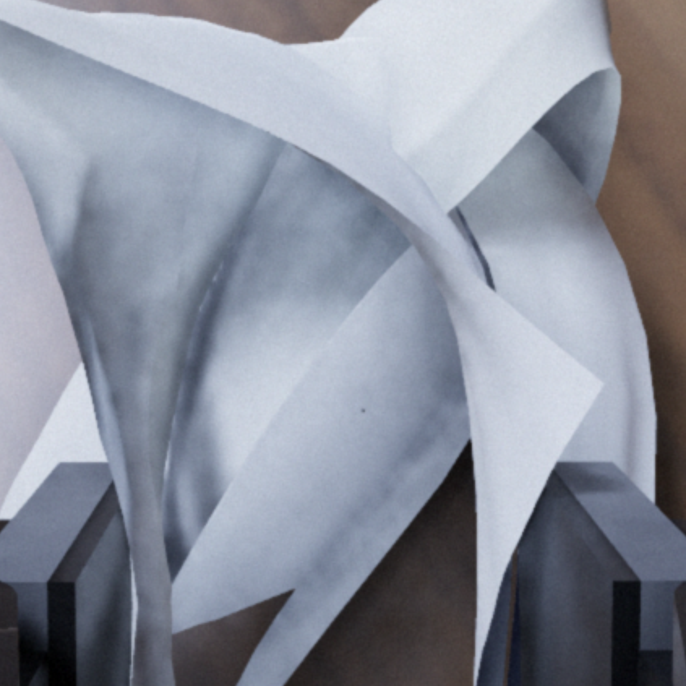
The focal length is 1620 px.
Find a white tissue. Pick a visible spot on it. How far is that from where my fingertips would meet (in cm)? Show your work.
Where the fingertips would meet: pixel (334, 611), depth ≈ 12.3 cm
White tissue: pixel (261, 344), depth ≈ 13.4 cm
Forward = object depth − fingertip depth = 13.4 − 12.3 = 1.1 cm
Right of the fingertips ≈ -0.6 cm
Down from the fingertips ≈ -2.0 cm
Distance = √(forward² + right² + down²) = √(1.1² + (-0.6)² + (-2.0)²) = 2.4 cm
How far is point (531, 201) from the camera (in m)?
0.150
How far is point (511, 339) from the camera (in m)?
0.115
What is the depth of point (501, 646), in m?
0.126
